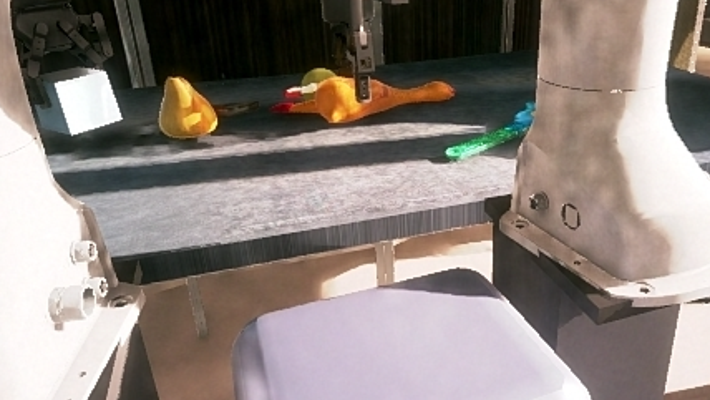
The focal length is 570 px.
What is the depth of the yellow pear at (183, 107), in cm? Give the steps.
Real size ~ 7.2 cm
Edge pixels: (162, 129), (198, 93)
Apparent size = sqrt((198 - 162)**2 + (129 - 93)**2) = 51 px
Depth = focal length * real size / apparent size = 570 * 7.2 / 51 = 80.5 cm
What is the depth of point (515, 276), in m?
0.587
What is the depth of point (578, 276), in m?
0.457
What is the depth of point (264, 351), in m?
0.373
